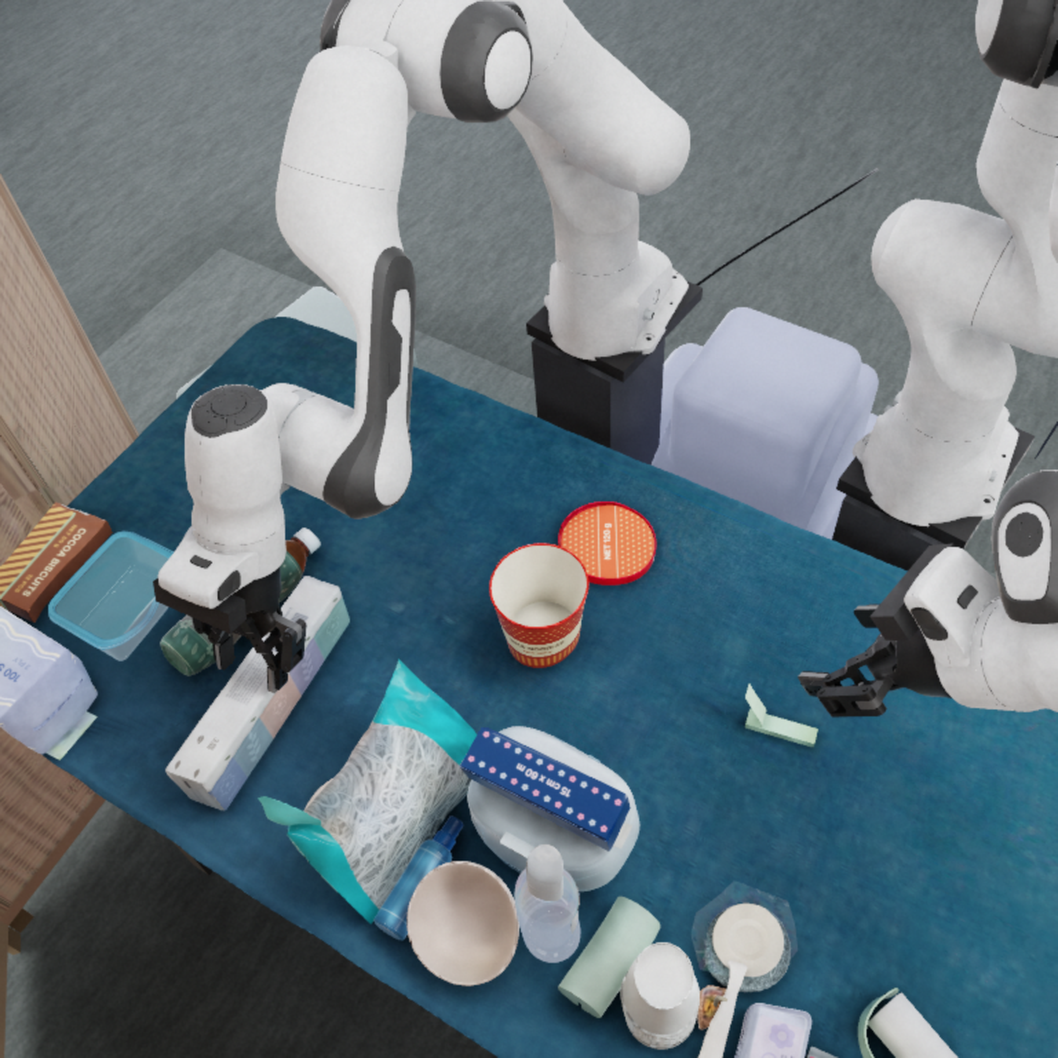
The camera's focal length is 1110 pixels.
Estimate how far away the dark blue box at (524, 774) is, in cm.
105.8
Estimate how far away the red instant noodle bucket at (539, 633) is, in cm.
130.4
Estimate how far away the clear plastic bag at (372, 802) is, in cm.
112.6
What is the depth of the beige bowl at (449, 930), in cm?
102.9
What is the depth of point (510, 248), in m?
2.885
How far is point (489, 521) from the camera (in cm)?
141.7
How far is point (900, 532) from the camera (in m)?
1.380
